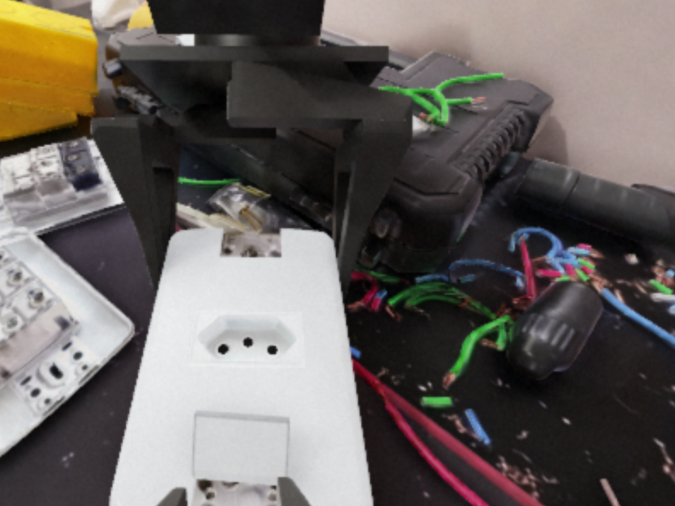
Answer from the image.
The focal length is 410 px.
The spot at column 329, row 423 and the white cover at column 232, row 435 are 0.034m apart.
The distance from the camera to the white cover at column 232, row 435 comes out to 0.119m.
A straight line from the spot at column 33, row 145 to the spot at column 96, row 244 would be 0.136m long.
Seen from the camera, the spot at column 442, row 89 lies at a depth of 0.287m.
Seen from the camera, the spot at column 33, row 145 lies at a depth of 0.280m.
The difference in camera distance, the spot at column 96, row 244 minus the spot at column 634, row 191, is -0.058m.
